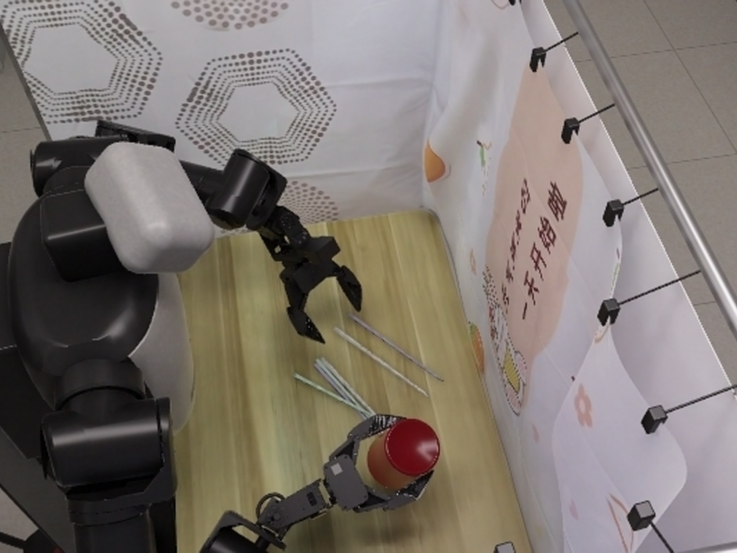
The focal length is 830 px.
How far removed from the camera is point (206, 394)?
5.292 feet

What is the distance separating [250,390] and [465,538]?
0.49m

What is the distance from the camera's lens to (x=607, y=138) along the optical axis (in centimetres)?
91.9

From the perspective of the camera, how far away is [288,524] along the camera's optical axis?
1.24 meters

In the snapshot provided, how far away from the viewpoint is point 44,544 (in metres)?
1.91

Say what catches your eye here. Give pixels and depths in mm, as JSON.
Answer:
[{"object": "red cup", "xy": [386, 465], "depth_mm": 1303}]

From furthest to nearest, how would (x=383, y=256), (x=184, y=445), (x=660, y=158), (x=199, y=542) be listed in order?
(x=383, y=256), (x=184, y=445), (x=199, y=542), (x=660, y=158)

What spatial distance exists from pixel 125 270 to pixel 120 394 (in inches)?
6.17

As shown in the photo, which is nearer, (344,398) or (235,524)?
(235,524)

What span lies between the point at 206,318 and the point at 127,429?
0.79 m

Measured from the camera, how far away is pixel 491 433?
5.103 ft

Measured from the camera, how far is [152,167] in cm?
97.3

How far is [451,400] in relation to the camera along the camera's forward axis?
159.8 centimetres

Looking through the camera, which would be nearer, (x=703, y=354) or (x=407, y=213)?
(x=703, y=354)

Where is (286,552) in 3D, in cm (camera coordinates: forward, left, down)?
(142.9, 14.0, 47.3)

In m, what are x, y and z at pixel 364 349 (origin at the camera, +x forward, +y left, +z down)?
(1.660, 0.008, 0.145)

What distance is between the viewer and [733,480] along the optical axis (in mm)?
748

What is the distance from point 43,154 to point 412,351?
0.80m
